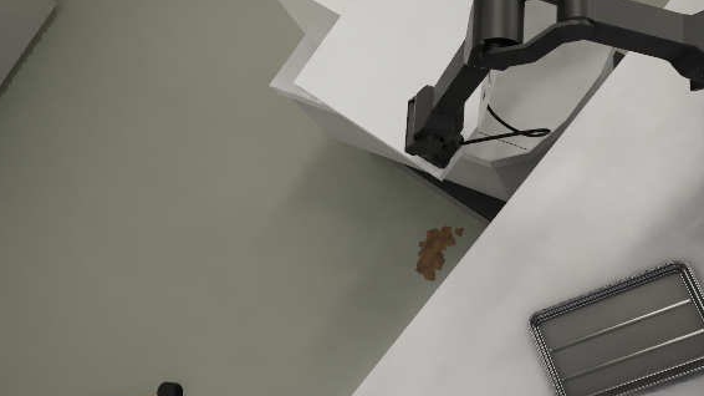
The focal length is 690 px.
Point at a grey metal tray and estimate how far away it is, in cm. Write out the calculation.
Pixel: (641, 339)
Opposite edges: (609, 284), (647, 387)
Apparent size = sqrt((647 - 609)**2 + (387 - 284)**2) = 110 px
True size ~ 15.1 cm
Depth = focal length * true size / apparent size = 690 * 15.1 / 110 = 94.7 cm
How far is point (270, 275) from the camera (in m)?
2.200
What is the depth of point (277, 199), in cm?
224.9
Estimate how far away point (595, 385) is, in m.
0.982
